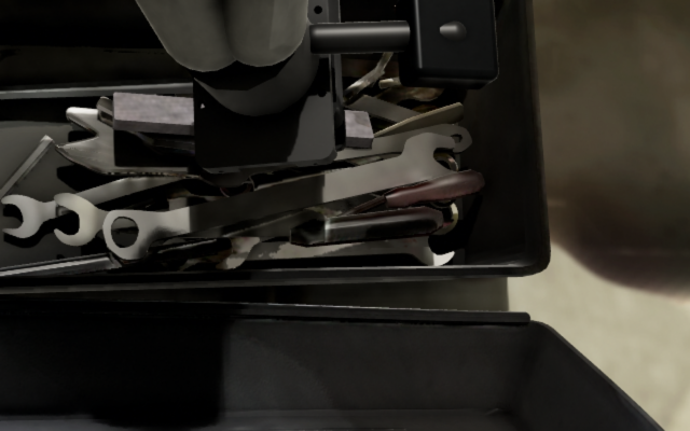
### Estimate the distance between the camera and the grey metal bar seen at 138,106. Answer in centimetres. Digits only.
67.9

### How distant is the largest spanner seen at 404,171 from the spot at pixel 518,158, in centimetres? Digits only.
6.7

### Does the spot at pixel 570,348 sit beyond the 100cm mark from the camera?
no

### Depth of the spot at pixel 364,106 minus depth of the spot at pixel 371,45, in centimetres? Digits only.
17.3

### Quick sanity check: the largest spanner seen at 404,171 more than 200cm out from the camera?
no

### Checking: how far is the spot at pixel 527,169 from my camera right now, in centimetres? Digits only.
66.7

### i need the depth for the spot at pixel 352,14
Answer in centimetres. Digits only.
73.2

### how far is it the grey metal bar seen at 138,106 to the spot at pixel 371,45
Answer in centimetres. Digits only.
17.3

